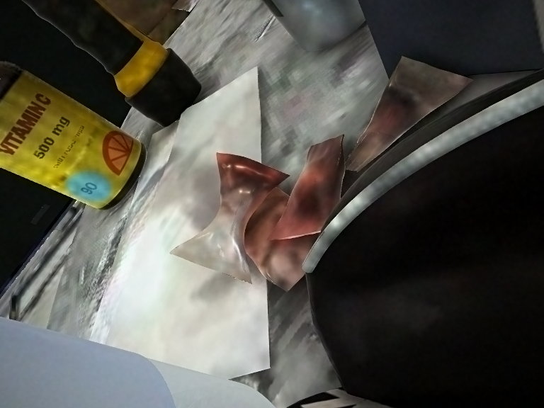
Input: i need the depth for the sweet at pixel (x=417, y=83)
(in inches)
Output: Roughly 5.1 inches
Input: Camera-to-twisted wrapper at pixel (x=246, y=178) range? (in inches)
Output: Roughly 5.7 inches
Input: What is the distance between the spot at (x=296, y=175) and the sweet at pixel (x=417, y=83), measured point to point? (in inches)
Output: Roughly 2.8 inches
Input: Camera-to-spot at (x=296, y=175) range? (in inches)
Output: Roughly 6.6 inches
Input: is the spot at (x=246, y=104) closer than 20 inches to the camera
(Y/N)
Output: Y
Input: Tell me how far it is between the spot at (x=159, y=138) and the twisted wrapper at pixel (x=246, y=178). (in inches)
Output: Roughly 8.2 inches
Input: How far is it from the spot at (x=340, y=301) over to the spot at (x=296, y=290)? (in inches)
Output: Roughly 2.5 inches
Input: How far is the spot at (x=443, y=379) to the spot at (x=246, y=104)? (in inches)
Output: Roughly 8.4 inches
